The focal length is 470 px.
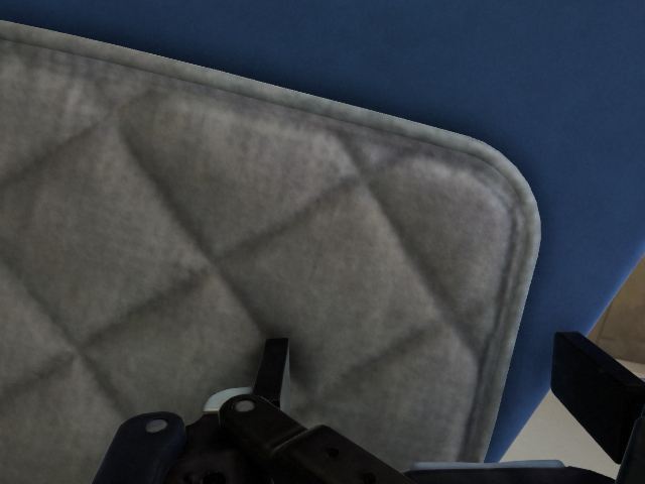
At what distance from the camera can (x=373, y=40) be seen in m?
0.147

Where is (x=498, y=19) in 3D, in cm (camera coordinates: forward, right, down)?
(14.8, 5.5, -6.9)

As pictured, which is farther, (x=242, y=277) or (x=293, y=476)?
(x=242, y=277)

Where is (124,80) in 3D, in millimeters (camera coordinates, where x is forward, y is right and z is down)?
(135, -57, -46)

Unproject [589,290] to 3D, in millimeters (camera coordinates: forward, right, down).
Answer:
(166, 93, 17)

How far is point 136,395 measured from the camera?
0.497 feet

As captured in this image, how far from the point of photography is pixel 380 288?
148mm

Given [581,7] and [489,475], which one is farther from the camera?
[581,7]

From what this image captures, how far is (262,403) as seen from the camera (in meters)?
0.108

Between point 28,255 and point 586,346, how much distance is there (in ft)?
0.548

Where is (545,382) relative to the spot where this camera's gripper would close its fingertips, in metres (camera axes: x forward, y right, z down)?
(0.006, 0.050, 0.015)

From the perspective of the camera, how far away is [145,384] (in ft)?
0.494

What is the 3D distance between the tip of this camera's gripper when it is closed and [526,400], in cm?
4.8

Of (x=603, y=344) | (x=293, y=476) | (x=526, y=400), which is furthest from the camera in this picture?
(x=603, y=344)

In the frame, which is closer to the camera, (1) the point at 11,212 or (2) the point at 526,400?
(1) the point at 11,212

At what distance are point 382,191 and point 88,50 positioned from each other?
0.093 meters

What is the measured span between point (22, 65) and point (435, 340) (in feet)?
0.483

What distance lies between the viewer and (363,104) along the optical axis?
5.91 inches

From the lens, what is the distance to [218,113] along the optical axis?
0.137m

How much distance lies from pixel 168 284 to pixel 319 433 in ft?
0.250

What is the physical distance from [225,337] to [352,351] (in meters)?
0.040

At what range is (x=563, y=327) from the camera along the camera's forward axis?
16.8 centimetres

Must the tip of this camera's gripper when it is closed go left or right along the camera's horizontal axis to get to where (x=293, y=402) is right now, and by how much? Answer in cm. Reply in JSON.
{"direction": "left", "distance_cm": 4.1}

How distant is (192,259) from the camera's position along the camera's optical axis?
0.473 ft

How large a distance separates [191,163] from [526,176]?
10.7cm

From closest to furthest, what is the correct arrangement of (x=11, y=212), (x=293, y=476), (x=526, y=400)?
1. (x=293, y=476)
2. (x=11, y=212)
3. (x=526, y=400)

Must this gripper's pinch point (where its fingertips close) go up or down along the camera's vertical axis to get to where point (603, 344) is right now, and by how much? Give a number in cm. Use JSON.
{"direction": "down", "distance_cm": 22.2}
